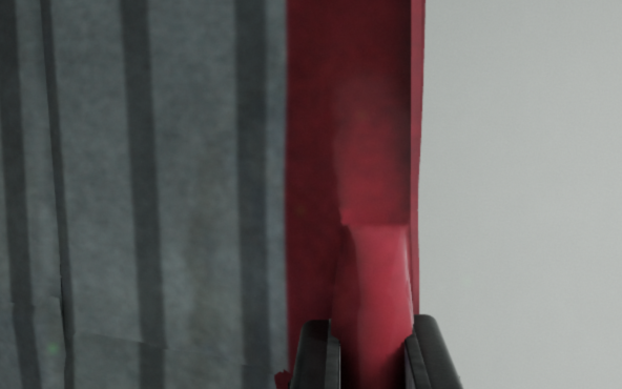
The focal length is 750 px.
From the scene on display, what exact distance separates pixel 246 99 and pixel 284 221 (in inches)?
0.96

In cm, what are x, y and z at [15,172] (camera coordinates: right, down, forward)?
(-6.7, -0.5, 17.4)

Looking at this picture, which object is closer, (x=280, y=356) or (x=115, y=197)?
(x=280, y=356)

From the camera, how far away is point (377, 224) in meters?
0.120

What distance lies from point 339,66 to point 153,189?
0.160 ft

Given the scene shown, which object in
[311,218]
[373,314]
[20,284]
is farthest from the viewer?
[20,284]

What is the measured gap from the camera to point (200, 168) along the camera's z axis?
147 millimetres

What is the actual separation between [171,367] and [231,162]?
4.8 centimetres

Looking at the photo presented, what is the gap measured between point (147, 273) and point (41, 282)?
0.104 feet

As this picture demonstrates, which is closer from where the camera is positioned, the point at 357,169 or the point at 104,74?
the point at 357,169

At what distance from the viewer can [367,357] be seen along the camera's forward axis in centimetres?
10.5

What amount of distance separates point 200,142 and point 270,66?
0.021m

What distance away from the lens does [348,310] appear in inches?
4.33

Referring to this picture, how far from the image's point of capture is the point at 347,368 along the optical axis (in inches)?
4.20

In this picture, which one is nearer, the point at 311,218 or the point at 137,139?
the point at 311,218

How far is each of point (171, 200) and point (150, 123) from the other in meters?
0.016

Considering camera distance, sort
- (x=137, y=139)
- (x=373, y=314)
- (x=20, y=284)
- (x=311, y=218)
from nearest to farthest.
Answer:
1. (x=373, y=314)
2. (x=311, y=218)
3. (x=137, y=139)
4. (x=20, y=284)

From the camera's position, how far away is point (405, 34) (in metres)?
0.126

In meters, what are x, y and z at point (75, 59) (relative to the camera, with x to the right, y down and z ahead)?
(-0.049, -0.028, 0.159)

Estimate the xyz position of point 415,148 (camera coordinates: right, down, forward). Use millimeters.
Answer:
(17, -8, 124)

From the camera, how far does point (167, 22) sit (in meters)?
0.147

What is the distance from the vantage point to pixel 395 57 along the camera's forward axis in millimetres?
127

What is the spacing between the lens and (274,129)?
5.38 inches
